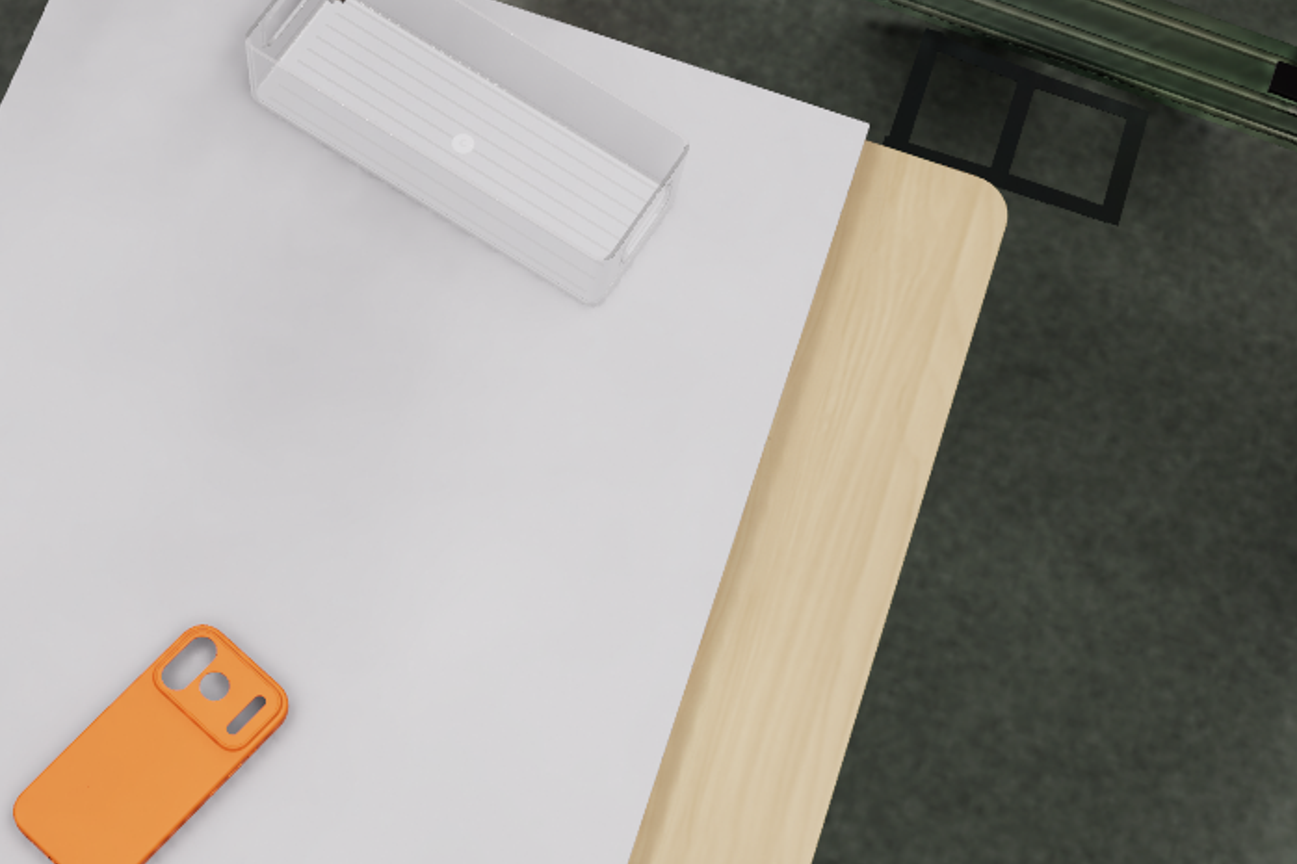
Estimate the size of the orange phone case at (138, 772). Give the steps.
Physical size ≈ 15.3 cm
Opposite edges: (52, 860), (252, 659)
Apparent size = sqrt((252 - 52)^2 + (860 - 659)^2) = 284 px
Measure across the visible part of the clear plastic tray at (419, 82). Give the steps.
Physical size ≈ 11.6 cm
Opposite edges: (410, 197), (512, 31)
Apparent size = sqrt((512 - 410)^2 + (197 - 31)^2) = 195 px
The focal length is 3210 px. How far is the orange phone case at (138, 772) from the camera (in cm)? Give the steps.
Distance = focal length * physical size / apparent size = 3210 * 15.3 / 284 = 172.9 cm
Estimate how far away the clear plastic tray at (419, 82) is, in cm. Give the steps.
Distance = focal length * physical size / apparent size = 3210 * 11.6 / 195 = 191.0 cm
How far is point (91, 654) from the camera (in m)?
1.797
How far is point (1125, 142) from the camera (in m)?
2.727
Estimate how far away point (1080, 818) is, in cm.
248.4
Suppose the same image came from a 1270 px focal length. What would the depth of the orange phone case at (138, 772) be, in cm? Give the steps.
Distance = focal length * physical size / apparent size = 1270 * 15.3 / 284 = 68.4 cm
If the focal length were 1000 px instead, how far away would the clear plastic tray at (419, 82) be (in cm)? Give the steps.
Distance = focal length * physical size / apparent size = 1000 * 11.6 / 195 = 59.5 cm
